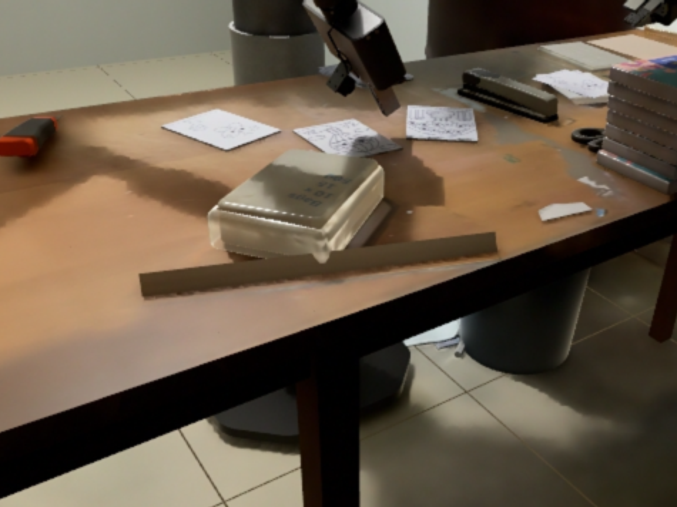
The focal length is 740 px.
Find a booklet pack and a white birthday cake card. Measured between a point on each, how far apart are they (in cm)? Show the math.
Booklet pack: at (666, 123), depth ≈ 82.8 cm
White birthday cake card: at (448, 128), depth ≈ 98.7 cm
Offset in the image plane ≈ 24.6 cm
Depth offset = 98.7 - 82.8 = 15.9 cm
Straight-line distance = √(offset in the image plane² + depth offset²) = √(24.6² + 15.9²) = 29.3 cm
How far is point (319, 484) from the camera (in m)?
0.738
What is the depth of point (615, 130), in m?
0.894
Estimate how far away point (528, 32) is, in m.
1.791
